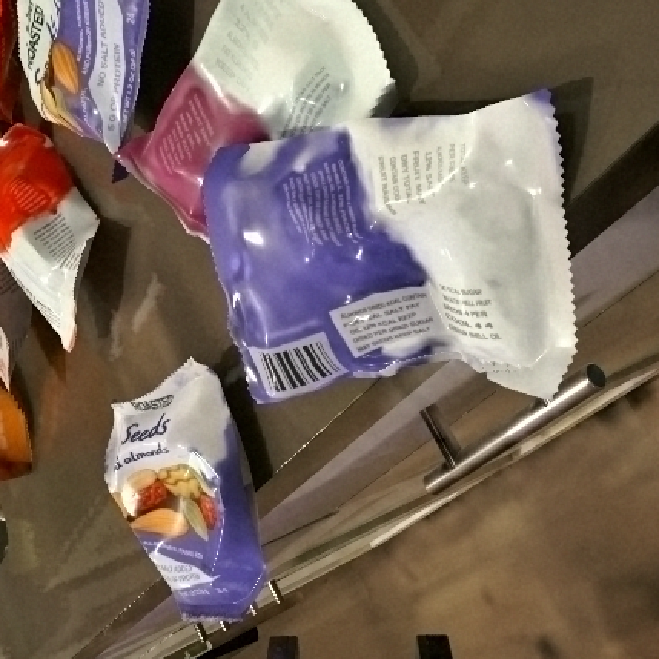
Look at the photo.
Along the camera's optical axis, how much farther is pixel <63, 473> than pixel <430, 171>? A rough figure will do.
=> 13 inches
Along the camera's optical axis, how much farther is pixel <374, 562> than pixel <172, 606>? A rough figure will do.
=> 47 inches
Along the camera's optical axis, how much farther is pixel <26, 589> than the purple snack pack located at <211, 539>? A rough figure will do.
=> 13 inches
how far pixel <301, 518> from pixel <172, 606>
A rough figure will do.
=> 7 inches
